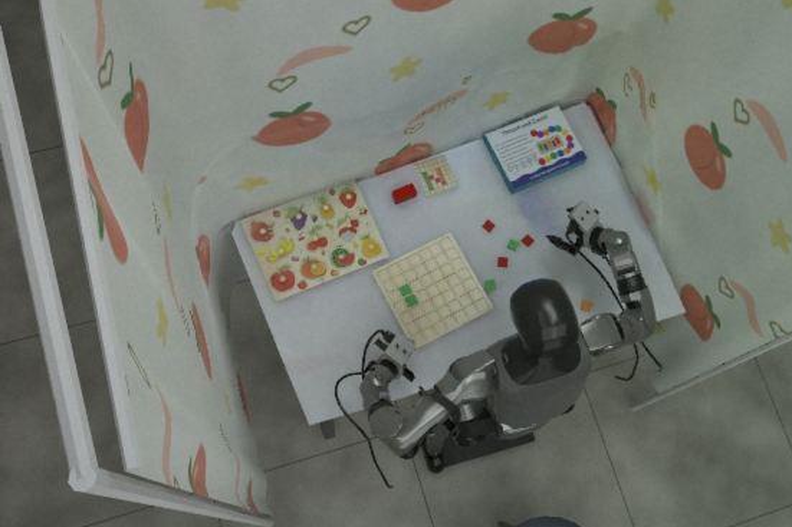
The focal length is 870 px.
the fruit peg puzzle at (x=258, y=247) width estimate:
1 foot
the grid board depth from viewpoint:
7 feet
